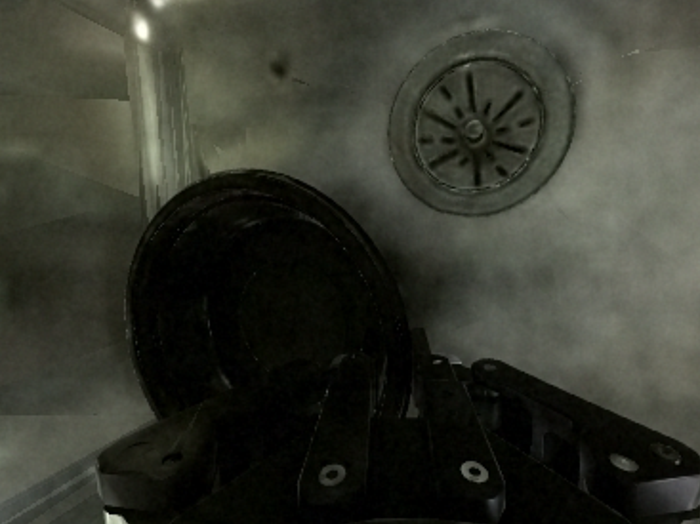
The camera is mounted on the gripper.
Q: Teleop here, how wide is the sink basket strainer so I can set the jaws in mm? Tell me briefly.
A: Approximately 82 mm.
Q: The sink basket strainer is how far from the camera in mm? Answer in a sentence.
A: I'd estimate 203 mm.
